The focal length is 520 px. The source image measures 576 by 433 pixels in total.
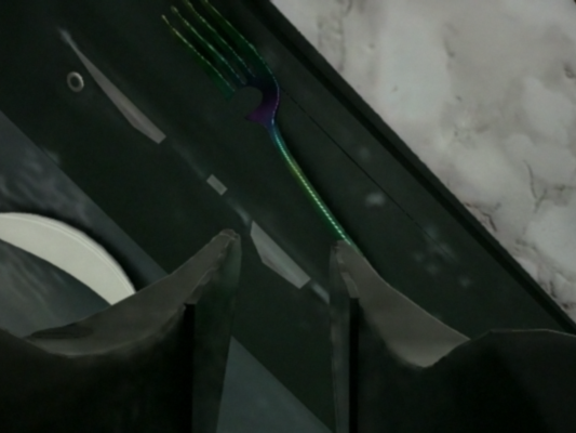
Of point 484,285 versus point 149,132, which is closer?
point 484,285

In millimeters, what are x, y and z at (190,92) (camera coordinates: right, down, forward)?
(-44, -56, 238)

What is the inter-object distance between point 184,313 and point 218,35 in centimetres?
15.3

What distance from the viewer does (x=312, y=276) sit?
254 mm

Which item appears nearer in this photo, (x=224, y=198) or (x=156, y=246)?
(x=224, y=198)

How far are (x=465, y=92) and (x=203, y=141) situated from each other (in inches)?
4.62

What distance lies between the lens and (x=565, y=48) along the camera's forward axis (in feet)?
0.594

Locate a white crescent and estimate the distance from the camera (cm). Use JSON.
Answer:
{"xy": [106, 274], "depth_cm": 28.6}

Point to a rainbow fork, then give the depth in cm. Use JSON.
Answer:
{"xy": [269, 81], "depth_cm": 22.3}

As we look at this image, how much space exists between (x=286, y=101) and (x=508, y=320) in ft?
0.446

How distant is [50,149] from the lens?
0.918 ft

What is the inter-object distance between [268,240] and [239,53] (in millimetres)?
88

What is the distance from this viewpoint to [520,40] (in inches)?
7.28

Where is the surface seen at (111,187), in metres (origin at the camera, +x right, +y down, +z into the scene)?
(-0.092, -0.015, 0.275)

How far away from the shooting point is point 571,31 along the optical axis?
7.04 inches

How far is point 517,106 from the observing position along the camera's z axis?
0.635 feet

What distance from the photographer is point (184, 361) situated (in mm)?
97

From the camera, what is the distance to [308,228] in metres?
0.245

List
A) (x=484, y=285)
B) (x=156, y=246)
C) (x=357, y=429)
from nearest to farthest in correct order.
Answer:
1. (x=357, y=429)
2. (x=484, y=285)
3. (x=156, y=246)
